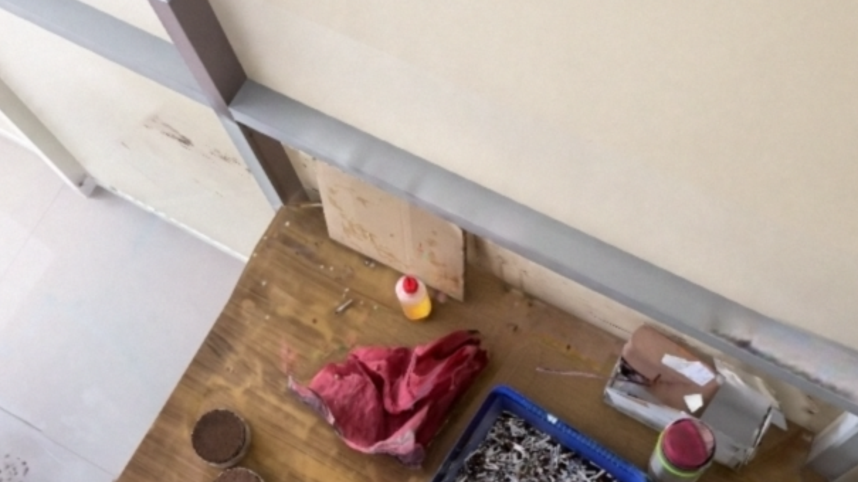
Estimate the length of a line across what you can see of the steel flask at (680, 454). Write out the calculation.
Real size ≈ 7.0 cm
Edges: (659, 435), (701, 474)
Apparent size = sqrt((701 - 659)^2 + (474 - 435)^2) = 57 px
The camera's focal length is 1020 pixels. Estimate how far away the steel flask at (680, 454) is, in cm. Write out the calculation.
Distance = focal length * real size / apparent size = 1020 * 7.0 / 57 = 125.3 cm
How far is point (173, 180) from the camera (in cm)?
219.1
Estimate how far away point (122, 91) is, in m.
1.787
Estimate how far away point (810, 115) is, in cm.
80.0
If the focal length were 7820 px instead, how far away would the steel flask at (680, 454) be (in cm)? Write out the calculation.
Distance = focal length * real size / apparent size = 7820 * 7.0 / 57 = 960.4 cm
